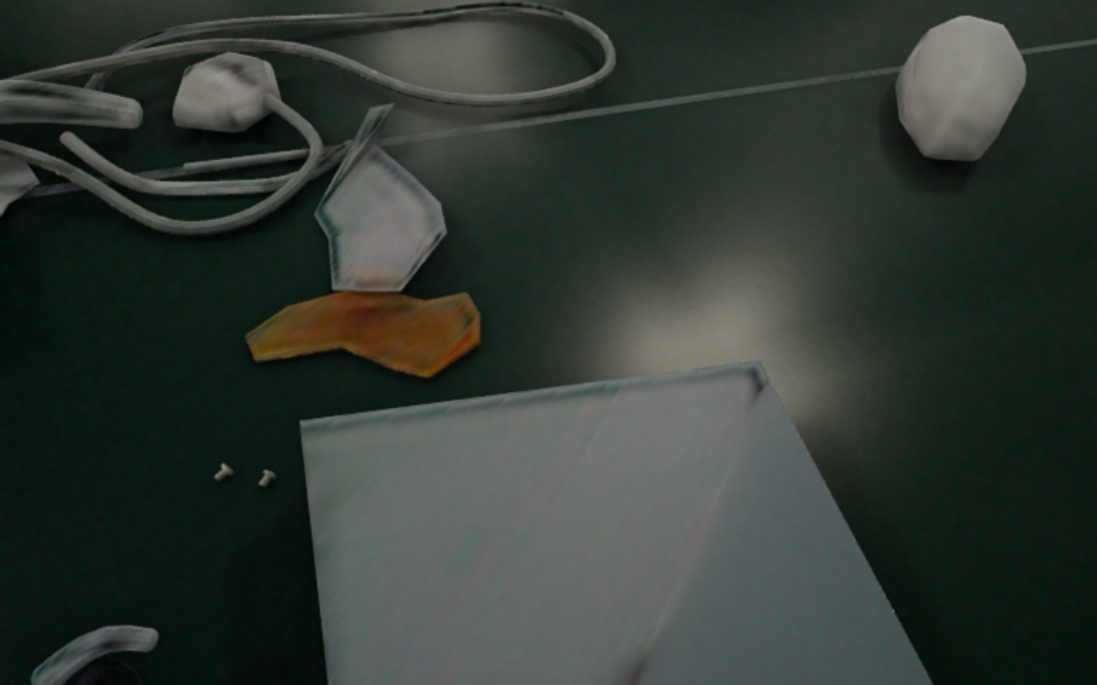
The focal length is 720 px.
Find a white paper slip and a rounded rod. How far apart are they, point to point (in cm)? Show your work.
White paper slip: pixel (363, 243), depth: about 28.9 cm
Rounded rod: pixel (36, 106), depth: about 27.8 cm
Difference across the image: about 13.4 cm
Depth difference = 28.9 - 27.8 = 1.1 cm
Straight-line distance = sqrt(difference across the image^2 + depth difference^2) = sqrt(13.4^2 + 1.1^2) = 13.4 cm
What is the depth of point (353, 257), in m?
0.286
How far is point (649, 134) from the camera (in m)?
0.374
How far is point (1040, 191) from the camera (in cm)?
40.3
